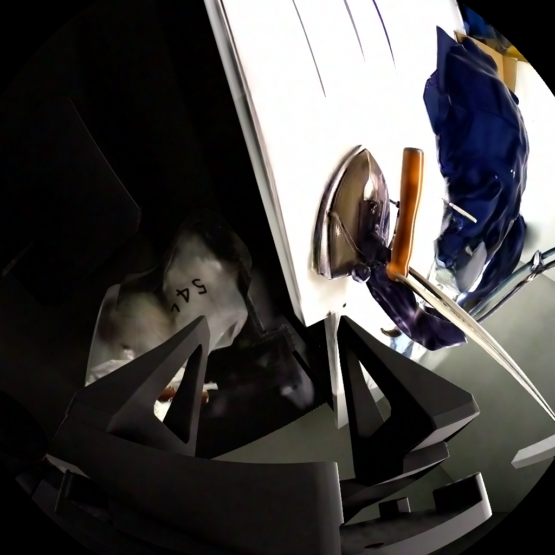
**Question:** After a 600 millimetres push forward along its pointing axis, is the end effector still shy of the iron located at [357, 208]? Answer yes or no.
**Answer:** No.

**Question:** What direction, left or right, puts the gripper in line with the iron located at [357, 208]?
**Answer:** Right.

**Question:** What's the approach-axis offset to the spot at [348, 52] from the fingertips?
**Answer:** 270 millimetres.

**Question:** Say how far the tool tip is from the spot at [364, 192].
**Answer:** 279 millimetres.

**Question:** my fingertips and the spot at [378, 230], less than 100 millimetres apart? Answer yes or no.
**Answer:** No.

